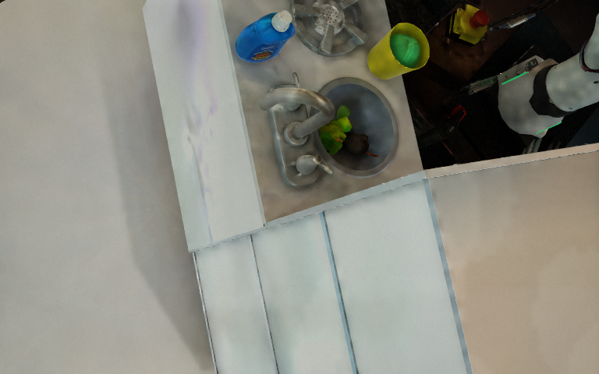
1. In the actual world, the surface at (338,170) is how far from the blue bottle at (264,36)?
about 9.6 inches
2. How far apart are the stop button at (462,32) and the yellow cup at (381,68) in real space, point to point?
about 24.2 inches
3. Now find how far the surface at (356,242) is from the surface at (188,27).
about 21.9 inches
4. What's the depth of the blue bottle at (264,36) in this frame?
about 37.3 inches
5. Could you estimate how far the yellow cup at (381,68) is from the camera?
about 43.1 inches
6. Has the surface at (338,170) got more than 100 inches of space between it and the camera? Yes or no?
no
7. How much is the distance from the surface at (437,94) to the surface at (476,155)?
about 6.8 inches
8. Give me the depth of the surface at (188,27).
about 45.9 inches
